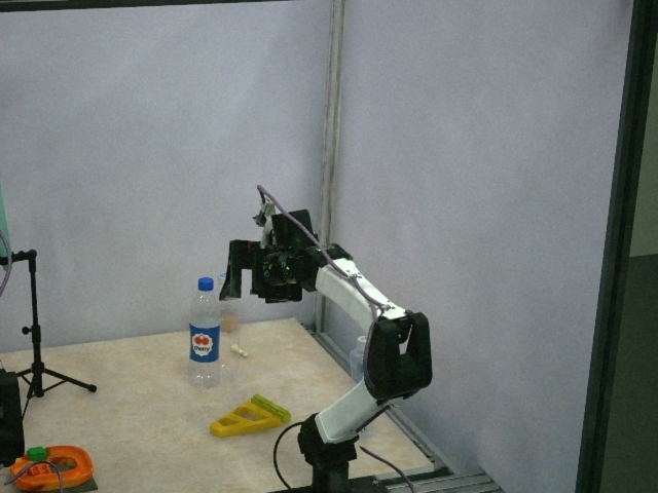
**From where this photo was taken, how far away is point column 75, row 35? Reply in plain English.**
I'd say 10.3 ft.

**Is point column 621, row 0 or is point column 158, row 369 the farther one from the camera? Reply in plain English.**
Farther: point column 158, row 369

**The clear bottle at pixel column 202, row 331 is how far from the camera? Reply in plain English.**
Its depth is about 10.3 ft.

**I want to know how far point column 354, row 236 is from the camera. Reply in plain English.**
Somewhere near 11.1 ft.

